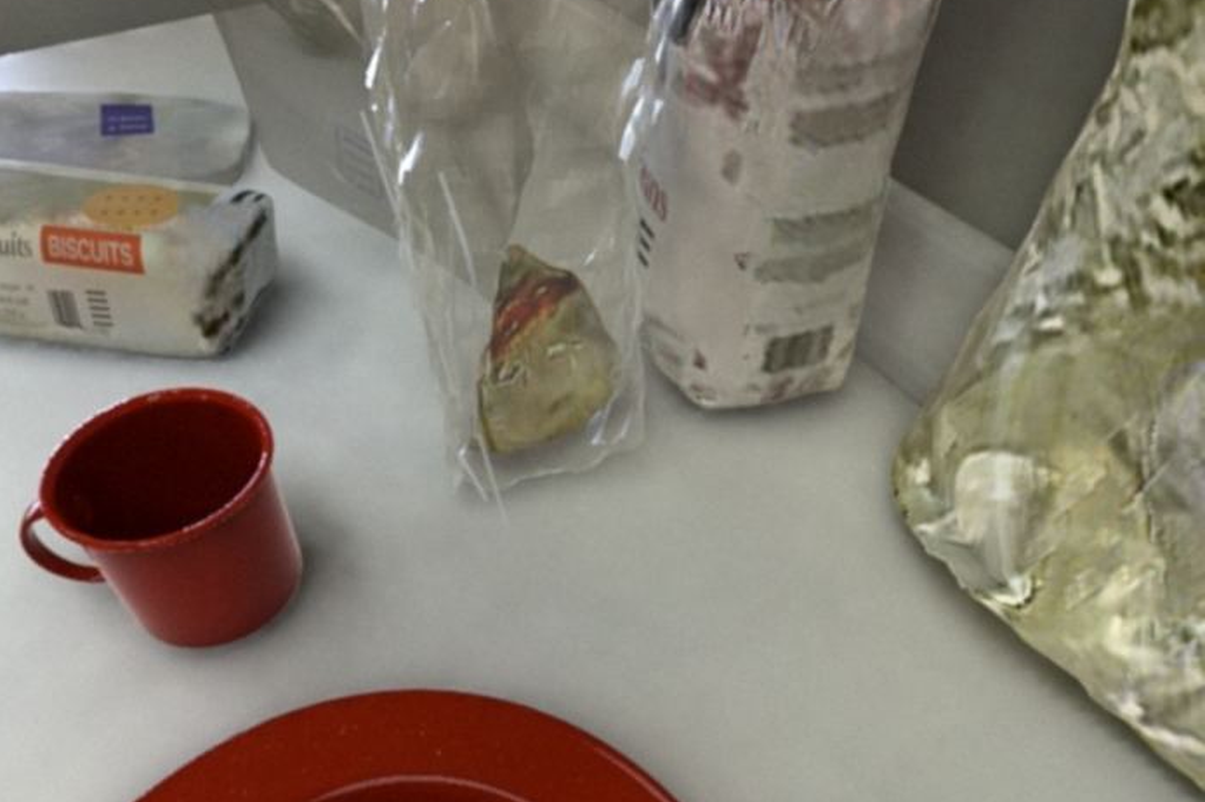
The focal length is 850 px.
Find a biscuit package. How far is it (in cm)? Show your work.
Pixel: (47, 271)
Endpoints: (58, 345), (80, 168)
Size in the image = √((80 − 58)² + (345 − 168)²) = 178 px
Real size ≈ 10.9 cm
Distance = focal length × real size / size in the image = 850 × 10.9 / 178 = 52.1 cm
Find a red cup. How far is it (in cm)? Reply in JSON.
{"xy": [198, 466], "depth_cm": 39.9}
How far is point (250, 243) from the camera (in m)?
0.495
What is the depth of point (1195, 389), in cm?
29.5
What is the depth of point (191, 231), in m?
0.481
